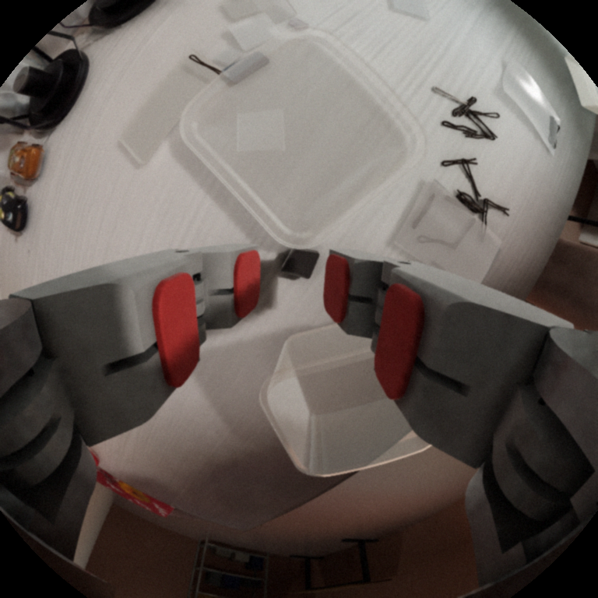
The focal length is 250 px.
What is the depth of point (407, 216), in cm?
17.5
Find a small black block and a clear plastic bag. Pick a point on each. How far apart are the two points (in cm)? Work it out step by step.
Small black block: pixel (296, 265), depth ≈ 17.8 cm
Clear plastic bag: pixel (445, 242), depth ≈ 17.6 cm
Difference across the image ≈ 12.2 cm
Depth difference = 17.8 - 17.6 = 0.2 cm
Total distance = √(difference across the image² + depth difference²) = √(12.2² + 0.2²) = 12.2 cm
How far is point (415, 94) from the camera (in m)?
0.138
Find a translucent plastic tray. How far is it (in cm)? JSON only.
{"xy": [331, 129], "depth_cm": 15.0}
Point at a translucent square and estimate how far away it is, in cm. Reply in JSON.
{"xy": [249, 124], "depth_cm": 14.4}
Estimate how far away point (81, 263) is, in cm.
18.3
